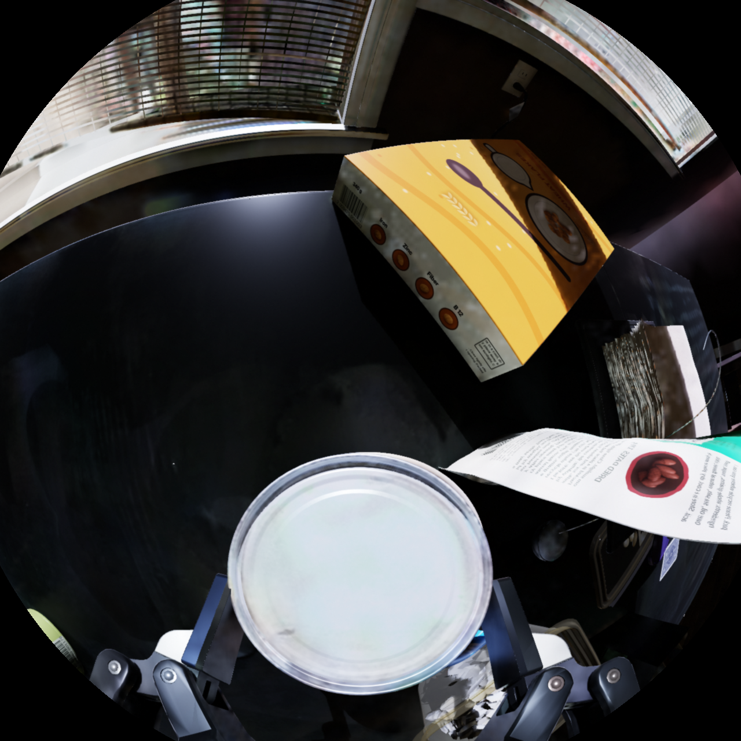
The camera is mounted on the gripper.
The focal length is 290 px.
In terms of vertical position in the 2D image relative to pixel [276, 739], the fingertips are further up.
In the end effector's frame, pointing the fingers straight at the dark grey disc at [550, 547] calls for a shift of 13.8 centimeters right and 7.8 centimeters down.
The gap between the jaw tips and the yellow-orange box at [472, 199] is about 24.8 centimeters.
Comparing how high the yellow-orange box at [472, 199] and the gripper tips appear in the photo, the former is higher.
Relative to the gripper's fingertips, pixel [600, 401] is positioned 19.4 centimeters right, 1.6 centimeters up and 10.8 centimeters forward.
